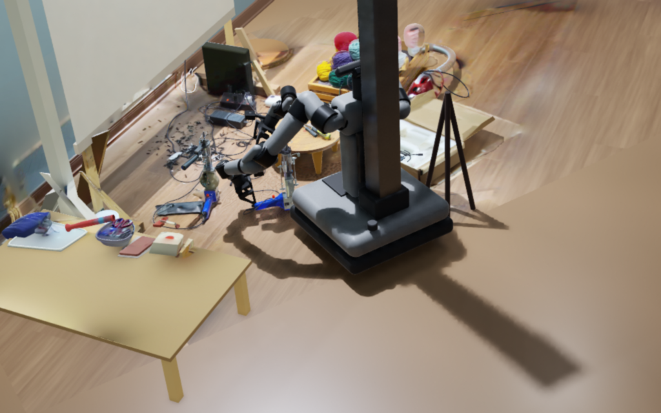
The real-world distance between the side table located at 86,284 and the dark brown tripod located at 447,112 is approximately 1.52m.
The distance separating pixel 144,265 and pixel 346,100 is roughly 0.96m.
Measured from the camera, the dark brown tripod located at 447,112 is 3.91m away.
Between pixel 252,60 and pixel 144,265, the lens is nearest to pixel 144,265.
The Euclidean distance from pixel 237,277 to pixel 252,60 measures 1.76m.
